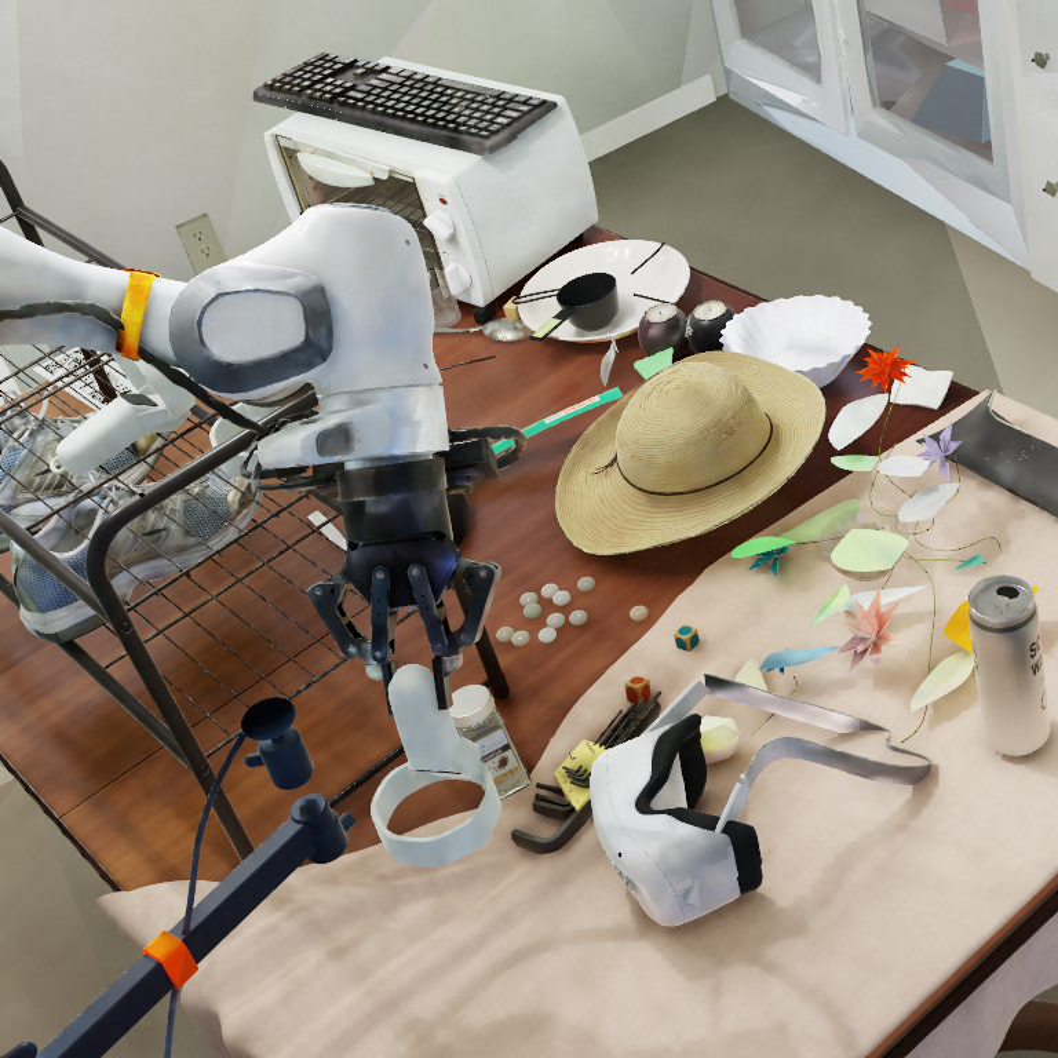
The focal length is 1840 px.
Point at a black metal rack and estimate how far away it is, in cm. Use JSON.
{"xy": [104, 599], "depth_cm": 144.9}
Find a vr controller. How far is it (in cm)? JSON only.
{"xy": [427, 740], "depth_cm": 130.4}
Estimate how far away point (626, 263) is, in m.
2.354
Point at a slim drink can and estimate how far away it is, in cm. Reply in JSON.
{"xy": [1014, 725], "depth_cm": 157.6}
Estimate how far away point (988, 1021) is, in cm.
152.3
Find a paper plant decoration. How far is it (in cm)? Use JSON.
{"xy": [922, 504], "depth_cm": 179.2}
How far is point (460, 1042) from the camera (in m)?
1.492
